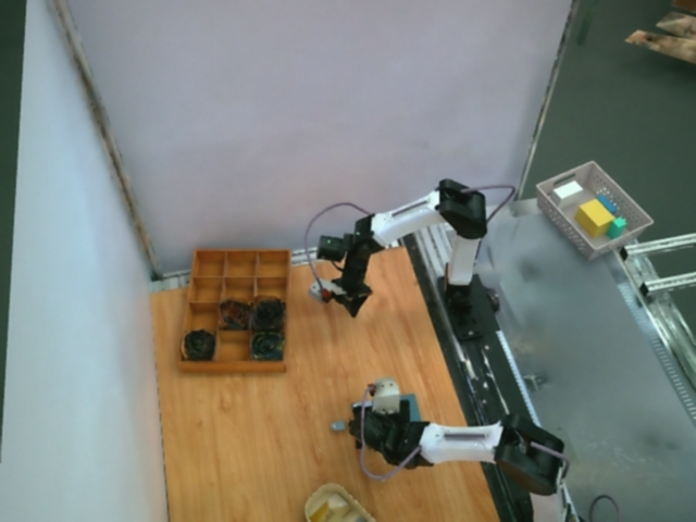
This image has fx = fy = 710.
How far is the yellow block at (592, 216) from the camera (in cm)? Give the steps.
True size ≈ 10.1 cm
Opposite edges: (581, 205), (606, 231)
Apparent size = sqrt((606 - 581)^2 + (231 - 205)^2) = 36 px
Depth = focal length * true size / apparent size = 710 * 10.1 / 36 = 199.2 cm
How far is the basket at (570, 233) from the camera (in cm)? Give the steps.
True size ≈ 26.5 cm
Opposite edges: (560, 174), (622, 244)
Apparent size = sqrt((622 - 560)^2 + (244 - 174)^2) = 94 px
Depth = focal length * true size / apparent size = 710 * 26.5 / 94 = 200.2 cm
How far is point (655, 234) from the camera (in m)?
3.01
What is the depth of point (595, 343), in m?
1.82
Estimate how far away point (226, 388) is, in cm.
174.1
